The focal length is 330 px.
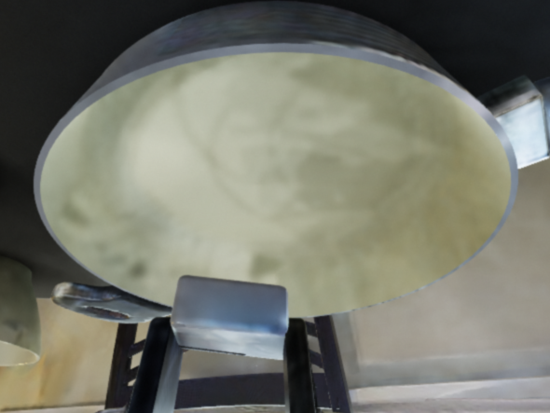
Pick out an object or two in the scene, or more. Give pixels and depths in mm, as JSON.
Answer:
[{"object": "frying pan", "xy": [393, 168], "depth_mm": 256}, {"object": "small rectangular box", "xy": [230, 318], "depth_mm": 97}]

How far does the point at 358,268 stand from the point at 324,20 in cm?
23.7

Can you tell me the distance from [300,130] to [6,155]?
21.9 centimetres

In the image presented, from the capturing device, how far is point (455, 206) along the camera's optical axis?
0.776ft

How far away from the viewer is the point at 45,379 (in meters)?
0.909

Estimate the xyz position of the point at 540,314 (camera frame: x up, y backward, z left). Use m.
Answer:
(-0.163, -0.521, -0.398)

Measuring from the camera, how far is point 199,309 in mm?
96

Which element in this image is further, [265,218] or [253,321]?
[265,218]

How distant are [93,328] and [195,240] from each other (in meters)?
0.820

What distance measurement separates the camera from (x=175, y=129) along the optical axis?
219 millimetres

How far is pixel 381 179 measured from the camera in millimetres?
266

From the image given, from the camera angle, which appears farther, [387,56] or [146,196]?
[146,196]

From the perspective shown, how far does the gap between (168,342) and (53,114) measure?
19.1 centimetres

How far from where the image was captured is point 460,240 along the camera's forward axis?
0.236 metres

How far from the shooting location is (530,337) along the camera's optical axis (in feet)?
1.677

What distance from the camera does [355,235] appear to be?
0.322m

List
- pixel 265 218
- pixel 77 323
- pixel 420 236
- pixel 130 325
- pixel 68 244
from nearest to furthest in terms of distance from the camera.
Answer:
pixel 68 244, pixel 420 236, pixel 265 218, pixel 130 325, pixel 77 323

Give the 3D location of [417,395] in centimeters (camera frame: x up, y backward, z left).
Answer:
(-27.5, -49.3, -20.5)
